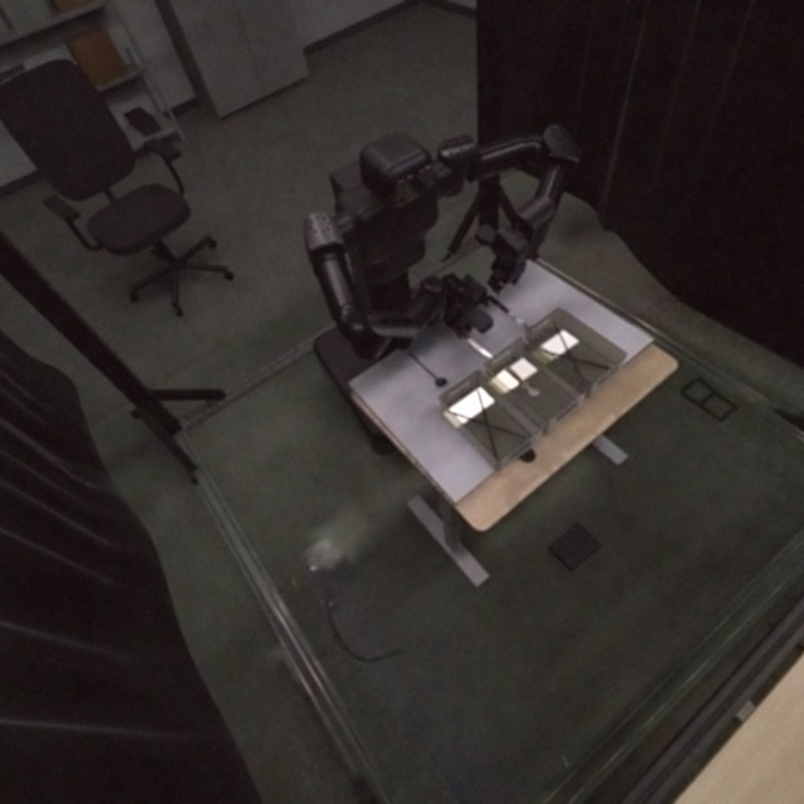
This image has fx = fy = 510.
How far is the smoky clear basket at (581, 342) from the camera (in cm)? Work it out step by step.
Real size ≈ 27.2 cm
Edge pixels: (545, 316), (610, 379)
Apparent size = sqrt((610 - 545)^2 + (379 - 316)^2) = 91 px
Distance from the camera = focal length * real size / apparent size = 510 * 27.2 / 91 = 152.4 cm
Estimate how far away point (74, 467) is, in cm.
204.5
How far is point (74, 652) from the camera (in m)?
1.23
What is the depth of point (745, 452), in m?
2.00
